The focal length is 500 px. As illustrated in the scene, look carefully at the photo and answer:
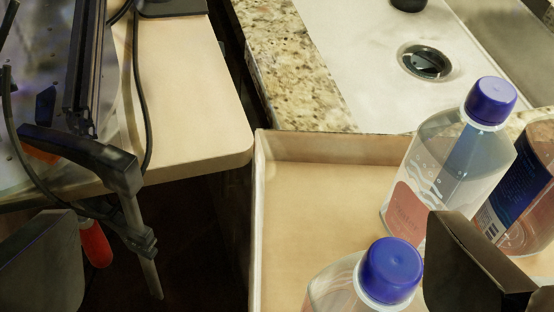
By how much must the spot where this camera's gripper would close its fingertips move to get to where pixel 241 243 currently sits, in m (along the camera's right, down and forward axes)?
(-0.066, 0.158, 0.892)

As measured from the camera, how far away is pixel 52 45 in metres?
0.49

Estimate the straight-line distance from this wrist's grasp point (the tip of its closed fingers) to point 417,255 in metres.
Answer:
0.15

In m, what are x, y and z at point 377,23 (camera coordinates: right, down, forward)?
(0.183, -0.242, 0.913)

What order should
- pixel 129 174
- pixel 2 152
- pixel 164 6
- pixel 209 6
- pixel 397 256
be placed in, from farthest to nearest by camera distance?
1. pixel 209 6
2. pixel 164 6
3. pixel 2 152
4. pixel 129 174
5. pixel 397 256

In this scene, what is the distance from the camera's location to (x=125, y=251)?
1.35 meters

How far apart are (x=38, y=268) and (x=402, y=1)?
3.064ft

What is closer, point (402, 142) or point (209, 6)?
point (402, 142)

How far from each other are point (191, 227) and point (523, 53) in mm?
958

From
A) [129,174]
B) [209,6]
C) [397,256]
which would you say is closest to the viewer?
[397,256]

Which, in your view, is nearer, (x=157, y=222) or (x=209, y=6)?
(x=209, y=6)

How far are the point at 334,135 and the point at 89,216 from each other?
0.23 metres

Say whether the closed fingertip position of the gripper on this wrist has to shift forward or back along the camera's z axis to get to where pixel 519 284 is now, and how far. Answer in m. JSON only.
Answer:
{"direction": "back", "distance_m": 0.045}

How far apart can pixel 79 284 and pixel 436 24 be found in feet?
3.03

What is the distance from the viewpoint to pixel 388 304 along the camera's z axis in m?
0.25

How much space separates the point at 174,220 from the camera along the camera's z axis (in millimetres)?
1425

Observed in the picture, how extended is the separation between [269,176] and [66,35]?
9.73 inches

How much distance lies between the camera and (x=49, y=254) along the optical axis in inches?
3.68

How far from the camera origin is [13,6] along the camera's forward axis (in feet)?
0.99

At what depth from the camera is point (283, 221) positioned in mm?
461

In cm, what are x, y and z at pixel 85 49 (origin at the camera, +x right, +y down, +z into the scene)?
(-16.4, -9.1, 42.8)

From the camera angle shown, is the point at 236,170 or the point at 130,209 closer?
the point at 130,209

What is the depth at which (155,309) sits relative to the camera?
4.134ft

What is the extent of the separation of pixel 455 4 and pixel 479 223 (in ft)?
2.03

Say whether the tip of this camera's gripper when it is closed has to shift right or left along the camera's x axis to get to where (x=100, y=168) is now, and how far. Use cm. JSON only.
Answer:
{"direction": "left", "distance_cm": 12.7}

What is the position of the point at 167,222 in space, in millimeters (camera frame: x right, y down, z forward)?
(-309, 188, 1420)

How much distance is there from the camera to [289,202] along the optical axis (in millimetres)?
475
